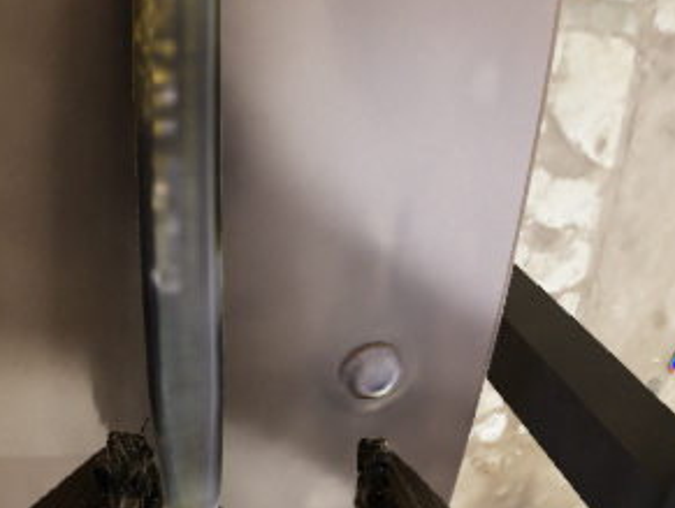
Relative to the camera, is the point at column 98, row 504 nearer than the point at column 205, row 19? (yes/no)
yes

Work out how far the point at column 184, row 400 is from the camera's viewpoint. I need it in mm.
130 mm

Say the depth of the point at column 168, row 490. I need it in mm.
137 mm

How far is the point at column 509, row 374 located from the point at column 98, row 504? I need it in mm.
342 mm

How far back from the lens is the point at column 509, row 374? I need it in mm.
389 mm

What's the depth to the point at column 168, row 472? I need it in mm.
135 mm

